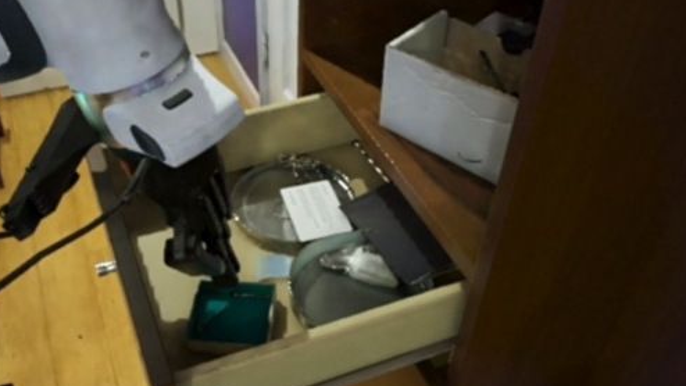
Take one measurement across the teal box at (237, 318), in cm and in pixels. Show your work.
Real size ≈ 7.6 cm
Edges: (190, 315), (273, 322)
Size in the image = √((273 − 190)² + (322 − 315)²) = 83 px
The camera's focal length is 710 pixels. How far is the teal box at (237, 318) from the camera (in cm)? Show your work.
Distance from the camera = focal length × real size / size in the image = 710 × 7.6 / 83 = 65.0 cm
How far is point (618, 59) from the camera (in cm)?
40.3
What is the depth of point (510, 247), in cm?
48.8
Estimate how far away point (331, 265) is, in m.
0.68
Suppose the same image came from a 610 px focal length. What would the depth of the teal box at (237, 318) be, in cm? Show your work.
Distance from the camera = focal length × real size / size in the image = 610 × 7.6 / 83 = 55.9 cm
